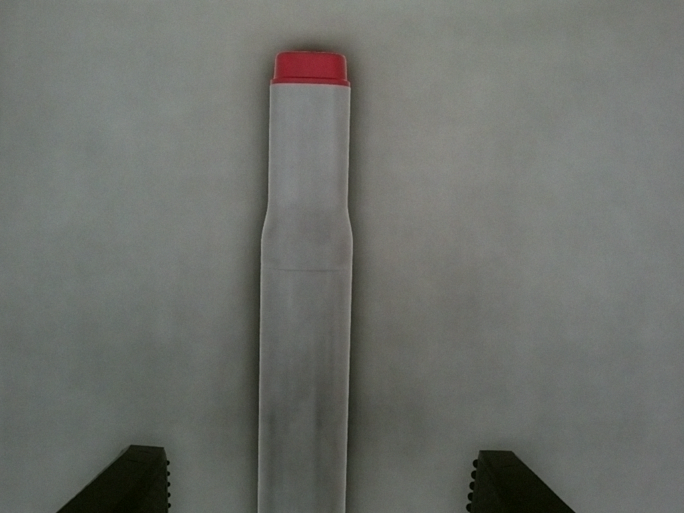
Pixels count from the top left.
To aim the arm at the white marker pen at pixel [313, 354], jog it 0.1 cm left and 2.1 cm up.
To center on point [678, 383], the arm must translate right.
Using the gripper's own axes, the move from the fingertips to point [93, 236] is 4.3 cm left, 3.7 cm up and 2.8 cm forward.
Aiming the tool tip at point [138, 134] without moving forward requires 3.4 cm left and 5.6 cm up.
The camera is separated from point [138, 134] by 13.4 cm.
